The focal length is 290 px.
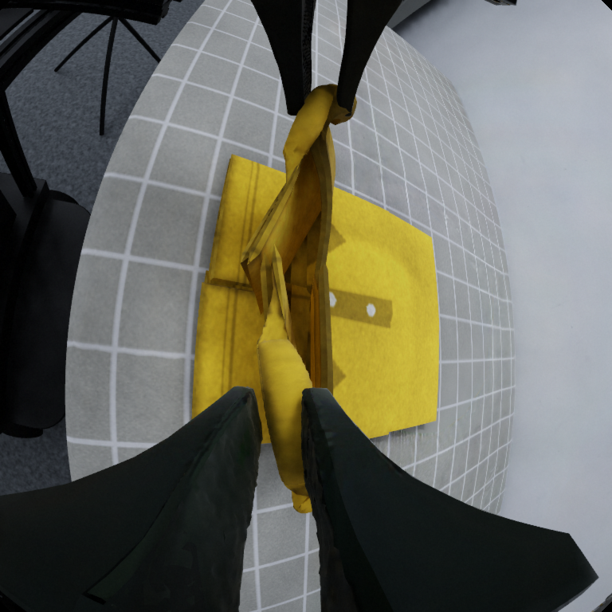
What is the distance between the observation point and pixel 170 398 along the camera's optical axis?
133 mm

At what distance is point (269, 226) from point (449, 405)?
26.7 cm

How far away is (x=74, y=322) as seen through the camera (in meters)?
0.11

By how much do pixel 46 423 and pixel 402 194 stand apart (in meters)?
0.79

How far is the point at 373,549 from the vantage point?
20mm

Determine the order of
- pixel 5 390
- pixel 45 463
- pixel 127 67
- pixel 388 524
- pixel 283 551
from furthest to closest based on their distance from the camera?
1. pixel 127 67
2. pixel 45 463
3. pixel 5 390
4. pixel 283 551
5. pixel 388 524

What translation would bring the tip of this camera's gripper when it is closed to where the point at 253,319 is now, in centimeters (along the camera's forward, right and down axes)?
(7.6, -2.3, -2.2)

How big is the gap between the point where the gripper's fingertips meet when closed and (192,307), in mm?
92

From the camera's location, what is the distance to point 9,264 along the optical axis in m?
0.39

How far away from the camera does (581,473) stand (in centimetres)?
25.5

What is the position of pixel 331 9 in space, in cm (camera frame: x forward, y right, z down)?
(30.2, 4.2, -48.2)

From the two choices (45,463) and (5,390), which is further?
(45,463)

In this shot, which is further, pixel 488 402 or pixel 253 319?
pixel 488 402

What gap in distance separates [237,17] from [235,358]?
33.4 cm

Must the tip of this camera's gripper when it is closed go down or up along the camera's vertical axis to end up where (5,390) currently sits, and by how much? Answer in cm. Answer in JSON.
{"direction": "down", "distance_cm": 15.9}

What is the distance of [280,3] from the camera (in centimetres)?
6.0

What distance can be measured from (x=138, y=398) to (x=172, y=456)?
0.11 metres

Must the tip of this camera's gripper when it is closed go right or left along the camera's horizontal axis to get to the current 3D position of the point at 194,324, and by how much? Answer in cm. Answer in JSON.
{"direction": "left", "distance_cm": 5.4}

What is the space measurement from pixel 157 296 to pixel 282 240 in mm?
71

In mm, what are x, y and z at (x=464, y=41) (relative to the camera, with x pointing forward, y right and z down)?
(486, 436, -731)

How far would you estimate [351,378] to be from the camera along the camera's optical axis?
0.17 metres

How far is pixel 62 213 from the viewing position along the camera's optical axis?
0.51 metres

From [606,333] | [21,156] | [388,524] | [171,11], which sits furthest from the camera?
[171,11]

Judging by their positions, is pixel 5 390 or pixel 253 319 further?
pixel 5 390

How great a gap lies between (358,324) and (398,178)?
0.19 meters

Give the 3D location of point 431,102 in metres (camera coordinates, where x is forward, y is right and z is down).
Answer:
(0.403, 0.225, -0.364)

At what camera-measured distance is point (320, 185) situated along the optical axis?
11.8 centimetres
